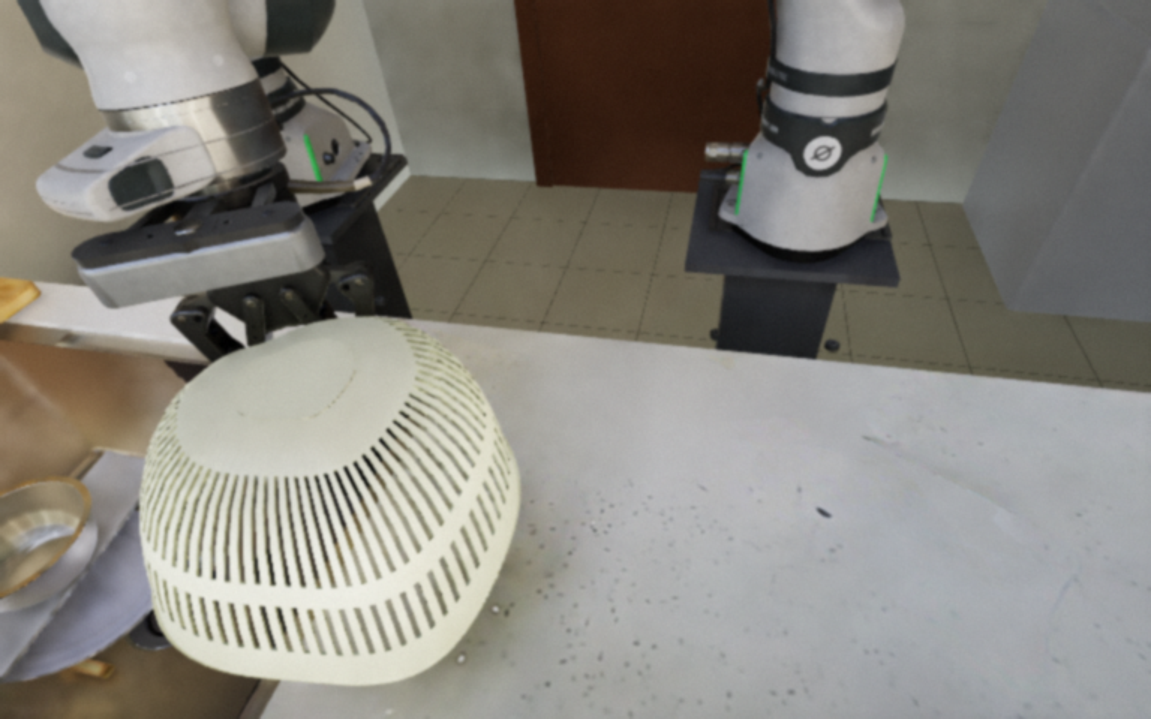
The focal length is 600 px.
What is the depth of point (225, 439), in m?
0.316
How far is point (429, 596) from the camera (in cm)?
32.5
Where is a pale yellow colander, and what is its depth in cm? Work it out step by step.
Position in the image: (360, 384)
Endpoints: (329, 319), (329, 684)
Size in the image = 684 − 319 = 365 px
Real size ≈ 20.9 cm
Depth = focal length × real size ÷ size in the image = 600 × 20.9 ÷ 365 = 34.4 cm
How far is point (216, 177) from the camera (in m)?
0.349
